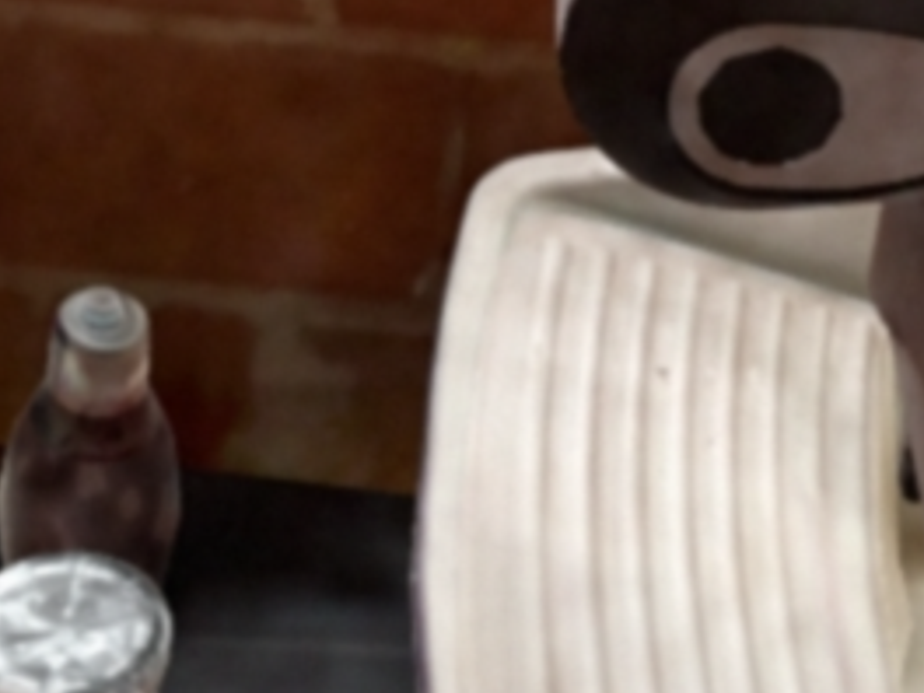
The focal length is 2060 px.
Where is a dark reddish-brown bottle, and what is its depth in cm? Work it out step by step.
Position in the image: (64, 460)
Edge pixels: (4, 467), (178, 491)
Size in the image = sqrt((178 - 4)^2 + (491 - 467)^2) = 176 px
Real size: about 9.5 cm
Distance from the camera = focal length * real size / size in the image = 2060 * 9.5 / 176 = 111.2 cm
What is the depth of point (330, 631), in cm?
119.2
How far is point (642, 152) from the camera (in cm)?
49.1
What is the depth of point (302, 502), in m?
1.258
